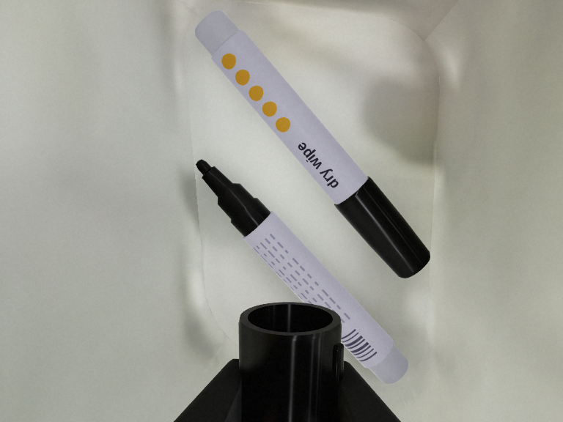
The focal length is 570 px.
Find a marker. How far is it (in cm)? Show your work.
Pixel: (300, 265)
Opposite edges: (197, 161), (402, 377)
Size in pixels = √((402 − 197)² + (377 − 161)²) = 298 px
True size ≈ 12.1 cm
Distance from the camera = focal length × true size ÷ size in pixels = 570 × 12.1 ÷ 298 = 23.1 cm
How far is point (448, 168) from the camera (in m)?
0.214
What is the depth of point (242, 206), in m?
0.225
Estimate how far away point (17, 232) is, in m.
0.137
